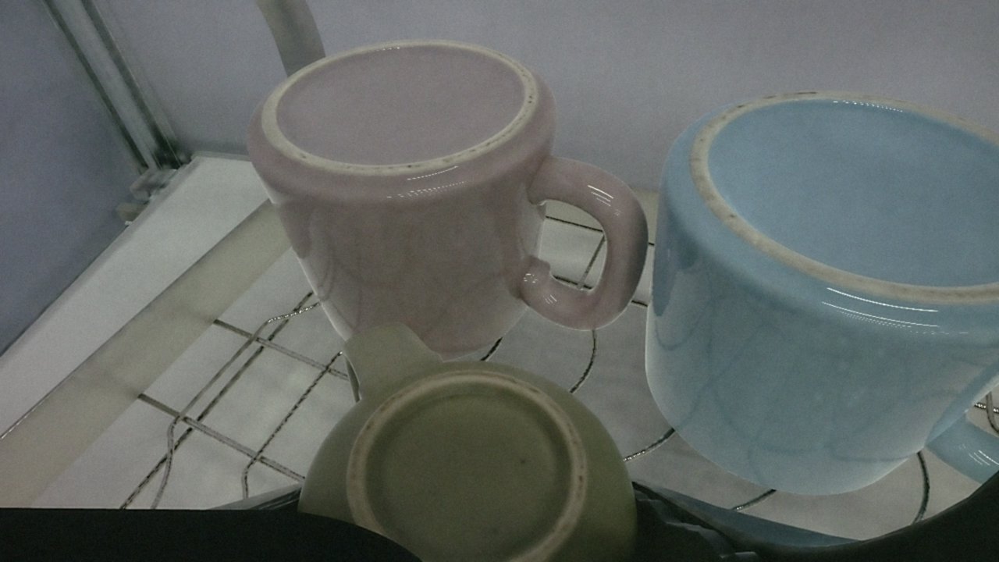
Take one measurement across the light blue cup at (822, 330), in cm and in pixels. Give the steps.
Actual size ≈ 12.3 cm
Edge pixels: (822, 90), (822, 494)
Apparent size = 494 − 90 = 404 px
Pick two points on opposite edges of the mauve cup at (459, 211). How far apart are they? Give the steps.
Actual size ≈ 12.0 cm
Edge pixels: (378, 42), (514, 324)
Apparent size = √((514 − 378)² + (324 − 42)²) = 313 px
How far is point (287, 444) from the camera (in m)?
0.268
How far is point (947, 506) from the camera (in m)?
0.235
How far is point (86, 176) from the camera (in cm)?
43.3
